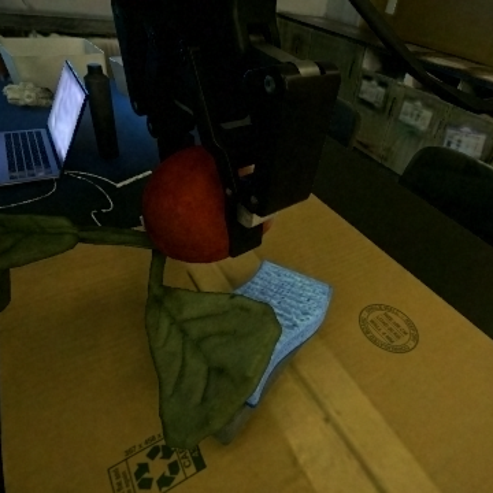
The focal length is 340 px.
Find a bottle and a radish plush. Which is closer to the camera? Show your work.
Bottle: pixel (99, 85), depth ≈ 87.4 cm
Radish plush: pixel (195, 347), depth ≈ 15.9 cm
Comparison: 15.9 < 87.4
Closer to the camera: radish plush
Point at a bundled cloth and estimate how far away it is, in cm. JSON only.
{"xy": [32, 91], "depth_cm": 113.8}
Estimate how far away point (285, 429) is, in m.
0.226
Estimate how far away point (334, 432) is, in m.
0.228
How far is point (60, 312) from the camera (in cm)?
27.4
